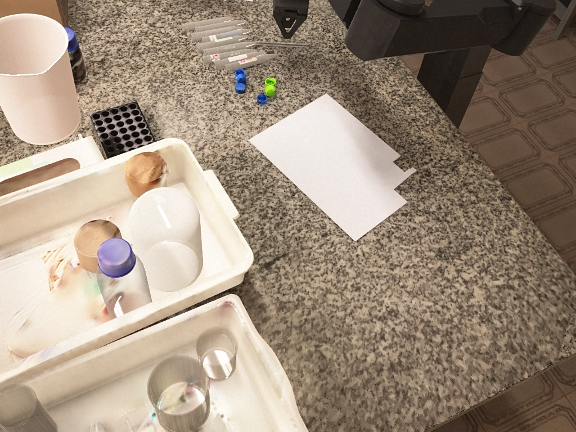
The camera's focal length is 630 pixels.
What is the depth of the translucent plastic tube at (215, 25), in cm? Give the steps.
True span ~ 12.1 cm
Endpoints: (194, 29), (246, 21)
Span in pixels = sqrt((246 - 194)**2 + (29 - 21)**2) = 53 px
Depth = focal length * true span / span in pixels = 630 * 12.1 / 53 = 143.8 cm
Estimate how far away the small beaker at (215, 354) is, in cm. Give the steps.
True span ~ 5.6 cm
Endpoints: (196, 354), (236, 354)
Span in pixels = 236 - 196 = 40 px
Depth = focal length * true span / span in pixels = 630 * 5.6 / 40 = 88.2 cm
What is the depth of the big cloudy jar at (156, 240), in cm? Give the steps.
True span ~ 10.0 cm
Endpoints: (132, 242), (201, 237)
Span in pixels = sqrt((201 - 132)**2 + (242 - 237)**2) = 69 px
Depth = focal length * true span / span in pixels = 630 * 10.0 / 69 = 91.3 cm
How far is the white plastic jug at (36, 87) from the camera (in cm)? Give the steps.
True span ~ 23.1 cm
Endpoints: (24, 13), (46, 145)
Span in pixels = sqrt((46 - 24)**2 + (145 - 13)**2) = 134 px
Depth = focal length * true span / span in pixels = 630 * 23.1 / 134 = 108.6 cm
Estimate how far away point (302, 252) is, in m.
1.076
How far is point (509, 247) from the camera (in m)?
1.114
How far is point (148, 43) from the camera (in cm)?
134.4
